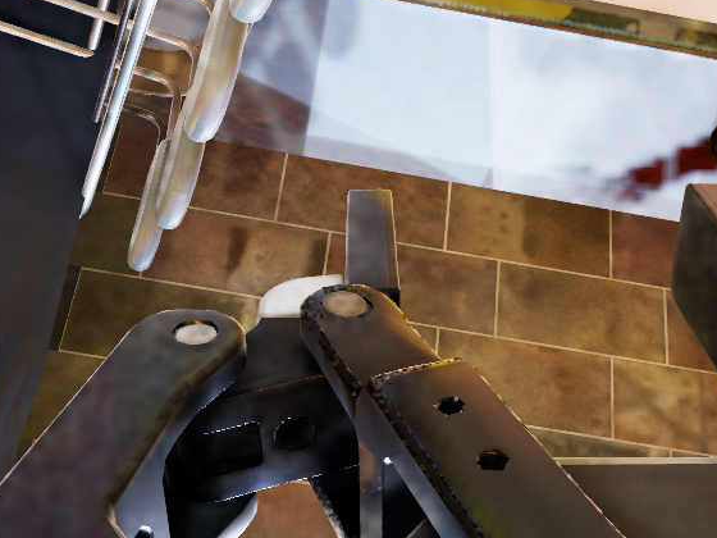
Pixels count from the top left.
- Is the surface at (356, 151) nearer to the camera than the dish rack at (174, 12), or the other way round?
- The dish rack at (174, 12)
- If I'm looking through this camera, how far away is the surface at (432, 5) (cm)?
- 45.6 centimeters
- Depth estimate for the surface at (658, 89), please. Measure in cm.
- 48.9 centimeters
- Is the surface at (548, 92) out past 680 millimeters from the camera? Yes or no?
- No
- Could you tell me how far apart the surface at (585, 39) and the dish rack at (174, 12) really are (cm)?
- 19.5 centimeters
